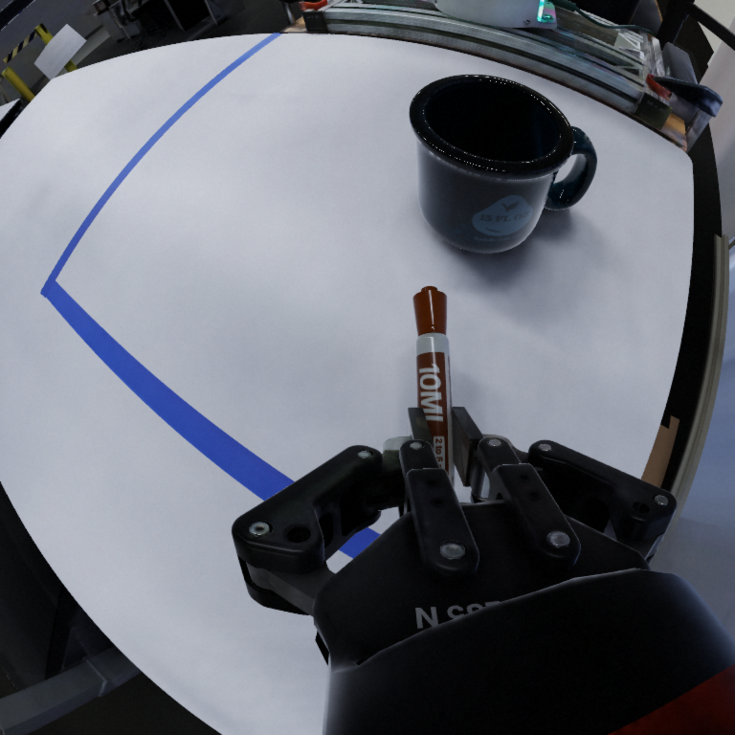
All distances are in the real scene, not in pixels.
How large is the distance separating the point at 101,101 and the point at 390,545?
86.1 centimetres

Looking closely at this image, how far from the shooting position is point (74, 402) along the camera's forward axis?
0.885 feet

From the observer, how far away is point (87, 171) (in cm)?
36.5

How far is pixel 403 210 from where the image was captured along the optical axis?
0.27 metres

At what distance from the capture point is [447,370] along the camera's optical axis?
0.17 meters

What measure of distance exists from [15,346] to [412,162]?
0.52 metres

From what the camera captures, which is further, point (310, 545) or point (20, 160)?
point (20, 160)

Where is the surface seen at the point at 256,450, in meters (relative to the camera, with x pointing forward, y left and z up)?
(0.236, 0.076, -0.057)

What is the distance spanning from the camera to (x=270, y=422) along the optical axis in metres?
0.24

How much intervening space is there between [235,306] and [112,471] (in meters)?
0.18

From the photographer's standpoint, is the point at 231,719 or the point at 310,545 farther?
the point at 231,719

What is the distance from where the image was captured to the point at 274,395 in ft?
0.80

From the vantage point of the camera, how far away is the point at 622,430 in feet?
0.68

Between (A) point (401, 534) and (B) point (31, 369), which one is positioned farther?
(B) point (31, 369)

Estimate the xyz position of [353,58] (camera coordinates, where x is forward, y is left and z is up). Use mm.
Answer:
(335, 17, 387)

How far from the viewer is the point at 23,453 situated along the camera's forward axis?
0.880 ft

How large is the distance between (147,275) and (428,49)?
427mm
